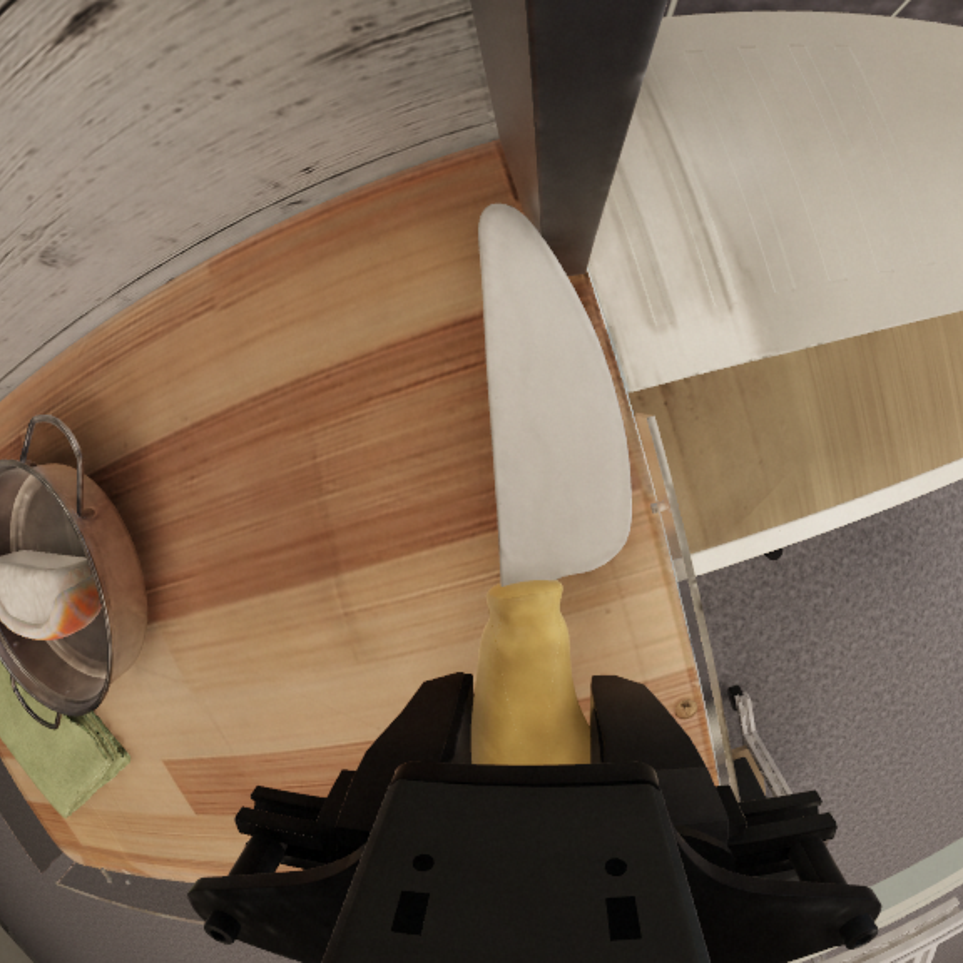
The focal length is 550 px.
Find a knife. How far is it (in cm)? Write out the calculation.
Position in the image: (532, 320)
Edges: (495, 484), (630, 486)
Size in pixels = √((630 - 495)² + (486 - 484)²) = 135 px
Physical size ≈ 2.7 cm
Depth = focal length · physical size / size in pixels = 550 · 2.7 / 135 = 11.0 cm
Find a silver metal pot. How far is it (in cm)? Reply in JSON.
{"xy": [14, 494], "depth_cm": 14.7}
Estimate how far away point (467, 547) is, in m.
0.16
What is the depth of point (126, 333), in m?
0.15
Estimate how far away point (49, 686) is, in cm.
14.4
